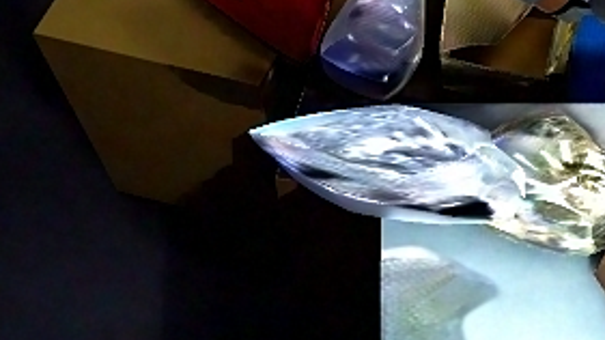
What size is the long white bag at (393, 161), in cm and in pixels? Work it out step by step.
Actual size ≈ 31.6 cm
Edges: (263, 149), (525, 175)
Apparent size = √((525 - 263)² + (175 - 149)²) = 263 px
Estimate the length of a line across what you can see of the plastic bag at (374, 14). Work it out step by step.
Actual size ≈ 13.3 cm
Edges: (346, 0), (423, 39)
Apparent size = √((423 - 346)² + (39 - 0)²) = 86 px
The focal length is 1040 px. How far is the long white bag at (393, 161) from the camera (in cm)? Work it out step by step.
Distance = focal length · actual size / apparent size = 1040 · 31.6 / 263 = 125.0 cm
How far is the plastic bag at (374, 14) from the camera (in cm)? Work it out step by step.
Distance = focal length · actual size / apparent size = 1040 · 13.3 / 86 = 160.8 cm
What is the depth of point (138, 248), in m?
2.115
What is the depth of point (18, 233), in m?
2.123
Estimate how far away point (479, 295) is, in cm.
129.5
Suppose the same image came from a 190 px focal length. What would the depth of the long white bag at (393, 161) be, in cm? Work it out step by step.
Distance = focal length · actual size / apparent size = 190 · 31.6 / 263 = 22.8 cm
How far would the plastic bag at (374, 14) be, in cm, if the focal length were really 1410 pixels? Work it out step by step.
Distance = focal length · actual size / apparent size = 1410 · 13.3 / 86 = 218.1 cm
